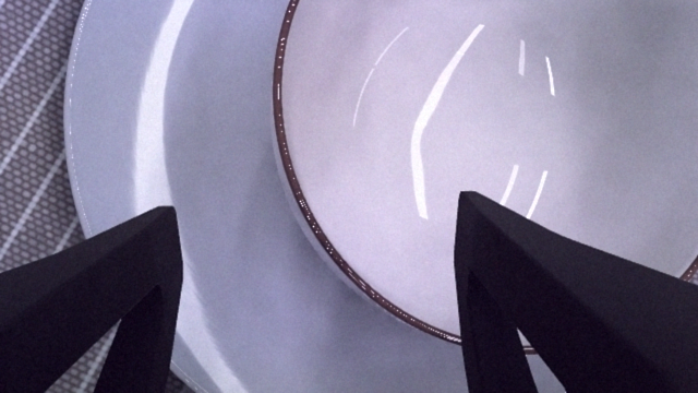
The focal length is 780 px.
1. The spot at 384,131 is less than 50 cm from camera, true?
yes
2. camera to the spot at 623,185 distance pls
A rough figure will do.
approximately 22 cm
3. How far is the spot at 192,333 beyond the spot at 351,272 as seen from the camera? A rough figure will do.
approximately 5 cm
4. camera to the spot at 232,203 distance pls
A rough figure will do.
approximately 23 cm
